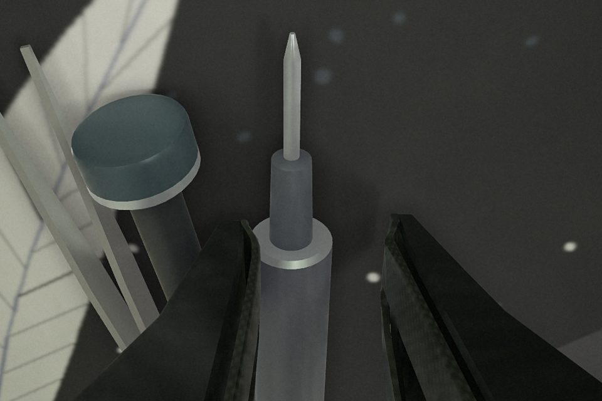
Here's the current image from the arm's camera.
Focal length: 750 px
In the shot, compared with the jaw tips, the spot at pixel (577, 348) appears lower.
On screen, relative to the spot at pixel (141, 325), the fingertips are higher.
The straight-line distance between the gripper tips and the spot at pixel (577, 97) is 1.8 in.
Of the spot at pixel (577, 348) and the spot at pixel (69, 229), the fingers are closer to the spot at pixel (69, 229).
